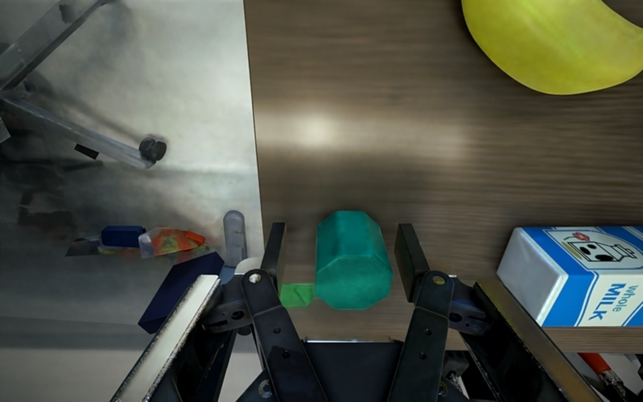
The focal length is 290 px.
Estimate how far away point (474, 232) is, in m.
0.179
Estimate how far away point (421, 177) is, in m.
0.160
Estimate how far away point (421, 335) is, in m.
0.094
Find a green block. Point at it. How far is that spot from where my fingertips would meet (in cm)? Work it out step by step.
Where the fingertips would meet: pixel (340, 230), depth ≈ 17.0 cm
Green block: pixel (342, 279), depth ≈ 14.4 cm
Forward = object depth - fingertip depth = 14.4 - 17.0 = -2.6 cm
Right of the fingertips ≈ 0.0 cm
Down from the fingertips ≈ 2.1 cm
Total distance = sqrt(forward^2 + right^2 + down^2) = sqrt((-2.6)^2 + 0.0^2 + 2.1^2) = 3.3 cm
